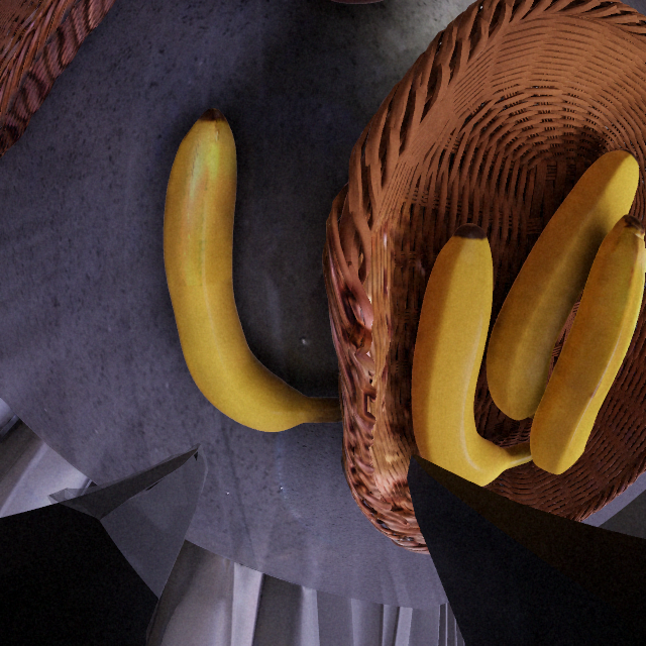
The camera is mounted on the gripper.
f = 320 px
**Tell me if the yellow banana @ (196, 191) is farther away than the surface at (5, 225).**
Nope

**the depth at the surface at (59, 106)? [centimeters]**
13.2cm

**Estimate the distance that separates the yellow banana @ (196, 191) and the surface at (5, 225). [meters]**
0.230m

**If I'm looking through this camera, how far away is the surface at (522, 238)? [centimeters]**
15.5cm

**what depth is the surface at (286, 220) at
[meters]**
0.168m

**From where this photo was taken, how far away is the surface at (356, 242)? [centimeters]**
9.6cm

